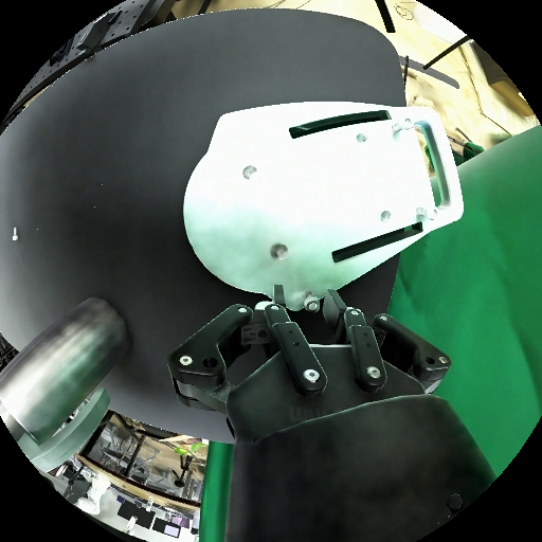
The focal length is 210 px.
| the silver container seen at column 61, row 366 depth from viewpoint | 11.7 cm |
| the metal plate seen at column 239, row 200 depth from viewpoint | 16.4 cm |
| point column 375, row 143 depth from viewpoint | 14.4 cm |
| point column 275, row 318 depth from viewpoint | 11.0 cm |
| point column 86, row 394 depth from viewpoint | 13.9 cm |
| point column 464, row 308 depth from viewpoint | 20.4 cm |
